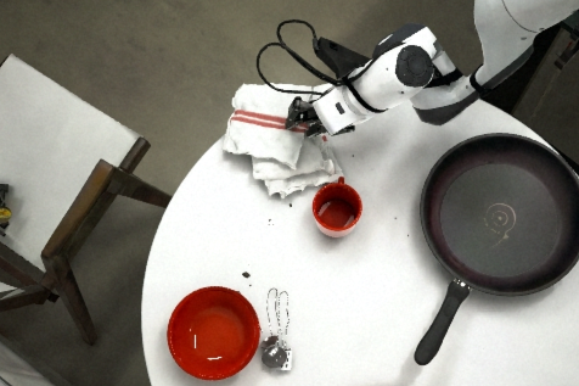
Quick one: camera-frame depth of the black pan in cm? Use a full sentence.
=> Measured from the camera, the black pan is 152 cm away.
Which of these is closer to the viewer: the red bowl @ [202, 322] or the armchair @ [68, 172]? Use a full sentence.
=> Looking at the red bowl @ [202, 322] and the armchair @ [68, 172], the camera sits closer to the red bowl.
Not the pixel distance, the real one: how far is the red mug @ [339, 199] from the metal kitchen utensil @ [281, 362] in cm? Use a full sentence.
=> Between the red mug @ [339, 199] and the metal kitchen utensil @ [281, 362], the distance is 33 cm.
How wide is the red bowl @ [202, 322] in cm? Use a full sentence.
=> The width across the red bowl @ [202, 322] works out to 16 cm.
